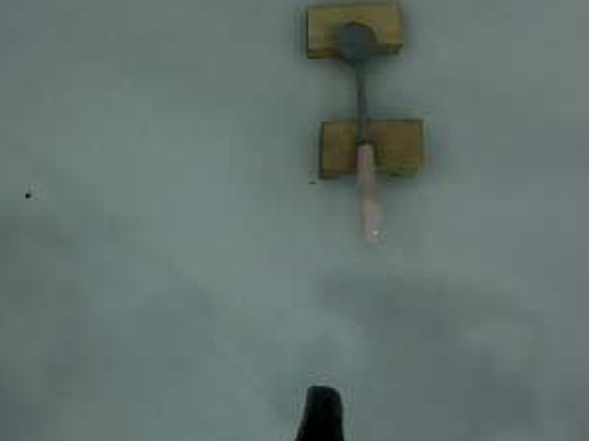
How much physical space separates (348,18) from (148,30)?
0.137 meters

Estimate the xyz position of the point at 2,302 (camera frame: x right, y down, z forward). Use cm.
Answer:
(-19.4, 5.5, 32.6)

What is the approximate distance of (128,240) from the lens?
13.13 inches

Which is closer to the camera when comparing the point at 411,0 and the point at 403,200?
the point at 403,200

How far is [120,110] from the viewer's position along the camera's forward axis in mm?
349

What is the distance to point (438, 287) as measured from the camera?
0.330 metres

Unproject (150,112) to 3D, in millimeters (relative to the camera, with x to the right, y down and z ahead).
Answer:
(-99, -73, 349)

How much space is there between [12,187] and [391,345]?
0.273 metres

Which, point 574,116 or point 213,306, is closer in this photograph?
point 213,306

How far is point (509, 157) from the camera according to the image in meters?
0.345

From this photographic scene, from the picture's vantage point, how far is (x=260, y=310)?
32.6 centimetres

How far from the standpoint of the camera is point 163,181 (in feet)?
1.117

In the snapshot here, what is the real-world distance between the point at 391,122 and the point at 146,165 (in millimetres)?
161

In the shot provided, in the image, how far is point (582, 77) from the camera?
1.162ft

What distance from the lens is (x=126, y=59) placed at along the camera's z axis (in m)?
0.355

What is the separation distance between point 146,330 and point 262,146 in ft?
0.470
